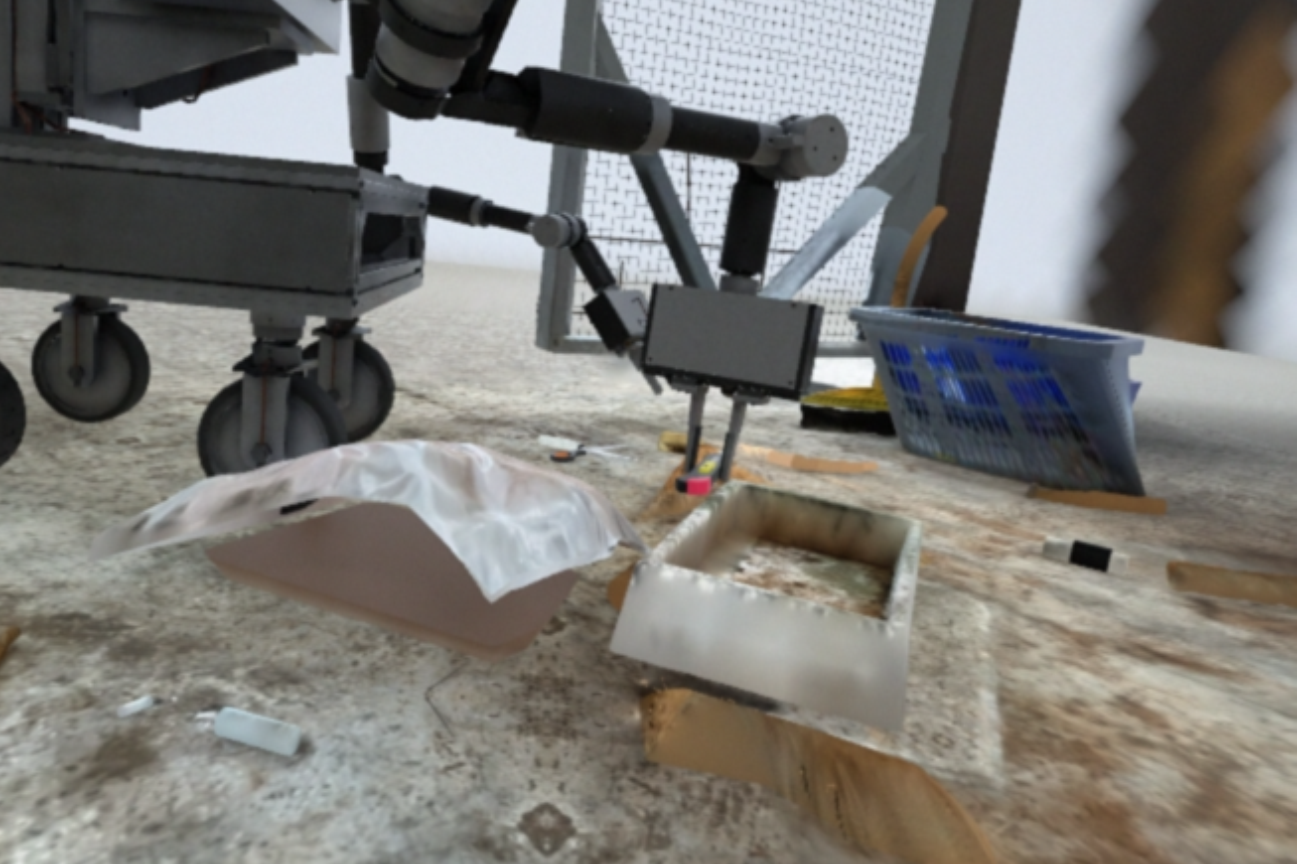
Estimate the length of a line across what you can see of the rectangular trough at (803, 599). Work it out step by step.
True size ≈ 21.2 cm
Opposite edges: (641, 559), (911, 626)
Size in pixels = sqrt((911 - 641)^2 + (626 - 559)^2) = 278 px
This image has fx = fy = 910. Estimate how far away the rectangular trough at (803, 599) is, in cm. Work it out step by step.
Depth = focal length * true size / size in pixels = 910 * 21.2 / 278 = 69.4 cm
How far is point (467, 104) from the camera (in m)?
0.638
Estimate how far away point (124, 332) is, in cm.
124.9
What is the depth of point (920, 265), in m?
1.963
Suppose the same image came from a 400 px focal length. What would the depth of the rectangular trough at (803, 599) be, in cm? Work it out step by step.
Depth = focal length * true size / size in pixels = 400 * 21.2 / 278 = 30.5 cm
